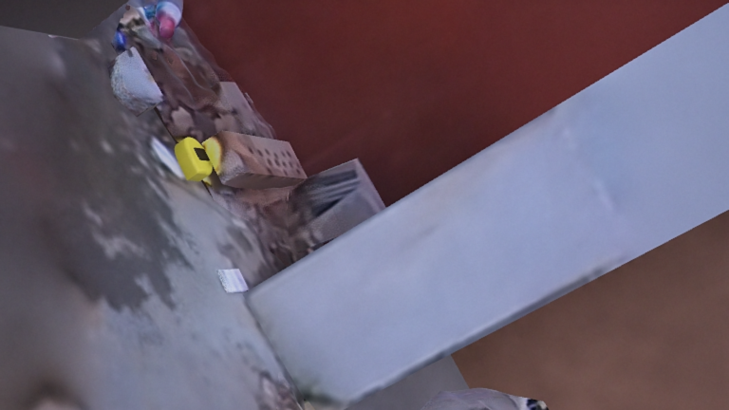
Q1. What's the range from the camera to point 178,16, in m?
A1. 1.536m

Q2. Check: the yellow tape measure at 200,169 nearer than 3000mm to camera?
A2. yes

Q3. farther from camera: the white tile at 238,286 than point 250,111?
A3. no

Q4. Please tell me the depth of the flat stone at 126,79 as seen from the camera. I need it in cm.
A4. 129.4cm

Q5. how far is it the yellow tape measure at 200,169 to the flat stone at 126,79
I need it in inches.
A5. 7.7in

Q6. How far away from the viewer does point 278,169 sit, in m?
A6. 1.522m

